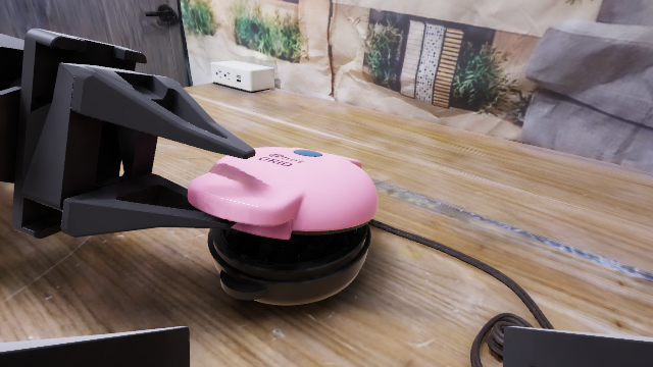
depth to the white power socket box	81.6 cm
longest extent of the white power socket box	15.3 cm
